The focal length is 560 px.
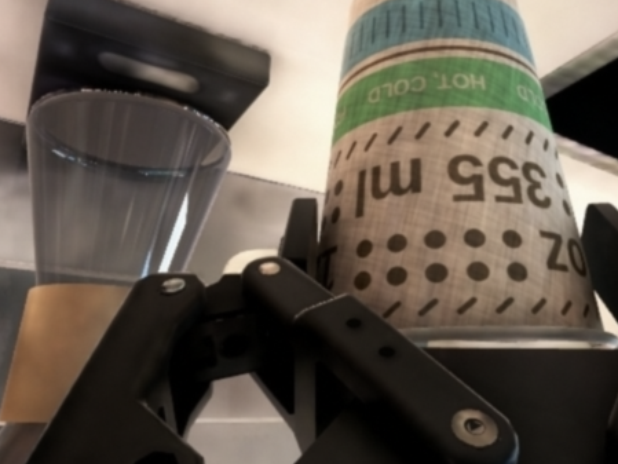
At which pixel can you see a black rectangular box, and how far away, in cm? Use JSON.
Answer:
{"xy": [117, 53], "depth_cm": 30.9}

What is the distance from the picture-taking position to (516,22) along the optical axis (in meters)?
0.161

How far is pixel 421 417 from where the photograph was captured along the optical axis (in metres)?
0.076

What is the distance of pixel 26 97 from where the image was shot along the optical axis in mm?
409

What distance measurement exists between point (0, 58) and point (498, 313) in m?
0.357

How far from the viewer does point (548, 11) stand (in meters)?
0.286

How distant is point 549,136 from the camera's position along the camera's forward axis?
0.150m

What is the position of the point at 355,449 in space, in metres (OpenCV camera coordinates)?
(0.007, 0.030, 0.080)

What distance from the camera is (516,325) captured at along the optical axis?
121 millimetres

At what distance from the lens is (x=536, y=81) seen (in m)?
0.157

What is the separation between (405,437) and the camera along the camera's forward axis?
78 mm

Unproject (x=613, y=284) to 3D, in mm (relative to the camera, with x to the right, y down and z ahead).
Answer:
(80, 14, 139)

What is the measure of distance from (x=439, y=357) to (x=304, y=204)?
6.8 centimetres
